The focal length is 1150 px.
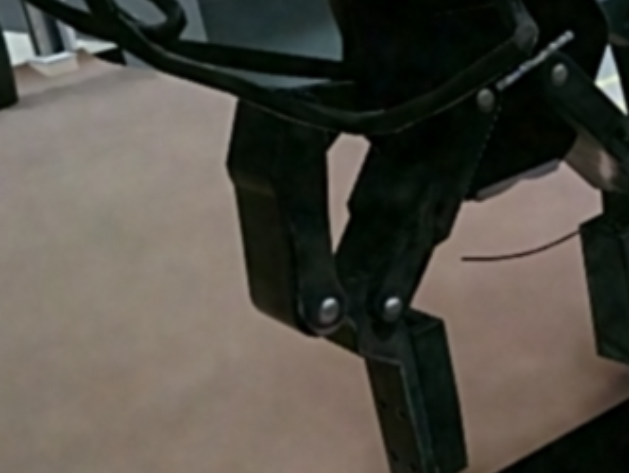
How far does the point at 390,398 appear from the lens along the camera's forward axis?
0.31 meters

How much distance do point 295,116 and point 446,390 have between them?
10.0cm

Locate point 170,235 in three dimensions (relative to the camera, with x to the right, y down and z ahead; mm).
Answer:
(-76, 0, 627)

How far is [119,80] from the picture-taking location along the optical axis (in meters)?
1.15

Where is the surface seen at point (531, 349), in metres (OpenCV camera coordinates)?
(0.077, 0.040, 0.402)

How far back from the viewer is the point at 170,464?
38.4 cm

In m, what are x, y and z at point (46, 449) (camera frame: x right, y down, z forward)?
(-0.094, 0.075, 0.416)

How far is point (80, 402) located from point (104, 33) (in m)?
0.23

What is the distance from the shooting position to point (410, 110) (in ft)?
0.76

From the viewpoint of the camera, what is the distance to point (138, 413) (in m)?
0.43

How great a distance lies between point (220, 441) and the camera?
39.1cm

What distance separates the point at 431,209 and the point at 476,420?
10.0 centimetres

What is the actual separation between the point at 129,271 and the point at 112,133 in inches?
13.81

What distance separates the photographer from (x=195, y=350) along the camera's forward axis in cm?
47.0

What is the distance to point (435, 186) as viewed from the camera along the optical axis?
289 millimetres

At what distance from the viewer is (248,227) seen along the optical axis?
29.2cm
